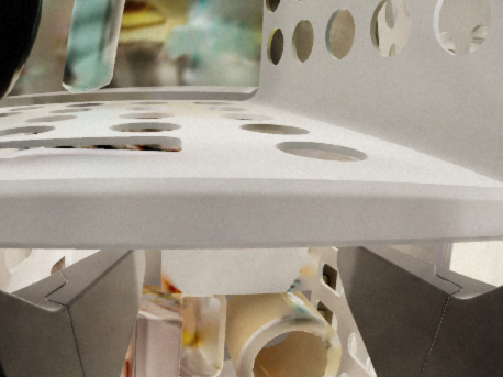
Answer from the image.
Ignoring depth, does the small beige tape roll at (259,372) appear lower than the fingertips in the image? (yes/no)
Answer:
Yes
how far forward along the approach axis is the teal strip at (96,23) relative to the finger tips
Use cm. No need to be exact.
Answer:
2 centimetres
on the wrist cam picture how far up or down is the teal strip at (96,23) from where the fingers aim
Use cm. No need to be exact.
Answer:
Up by 7 centimetres
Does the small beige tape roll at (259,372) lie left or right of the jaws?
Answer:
Right
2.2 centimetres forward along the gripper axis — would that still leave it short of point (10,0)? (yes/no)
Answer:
No
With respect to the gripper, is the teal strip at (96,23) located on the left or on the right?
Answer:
Left
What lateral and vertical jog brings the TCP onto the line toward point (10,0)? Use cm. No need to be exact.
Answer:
Left by 7 centimetres; up by 8 centimetres
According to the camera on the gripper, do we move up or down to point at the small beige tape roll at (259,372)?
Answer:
Down
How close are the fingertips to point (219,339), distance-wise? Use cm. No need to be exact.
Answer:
6 centimetres
